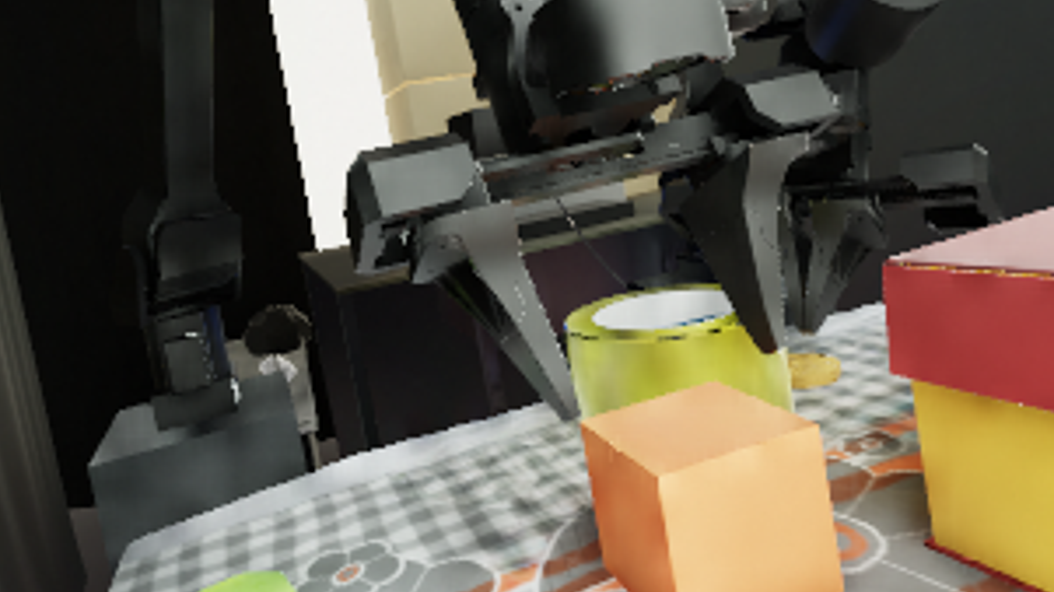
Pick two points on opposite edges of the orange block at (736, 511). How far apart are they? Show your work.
Real size ~ 8.0 cm
Endpoints: (599, 536), (829, 495)
Size in pixels = sqrt((829 - 599)**2 + (536 - 495)**2) = 234 px
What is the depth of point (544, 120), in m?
0.252
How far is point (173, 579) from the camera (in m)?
0.325
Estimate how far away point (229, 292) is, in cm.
59.7
